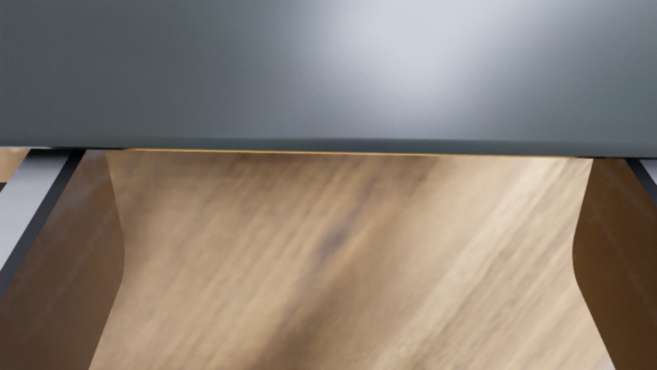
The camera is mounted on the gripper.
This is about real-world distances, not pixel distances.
| the spot at pixel x=310, y=261–the spot at pixel x=81, y=140 distance | 6 inches |
| range the spot at pixel x=632, y=38 to the spot at pixel x=621, y=167 | 1 inch |
| sensor-to-spot at pixel x=310, y=261 distance | 8 inches |
| the spot at pixel x=621, y=167 vs the spot at pixel x=632, y=38 nearer camera | the spot at pixel x=632, y=38 |
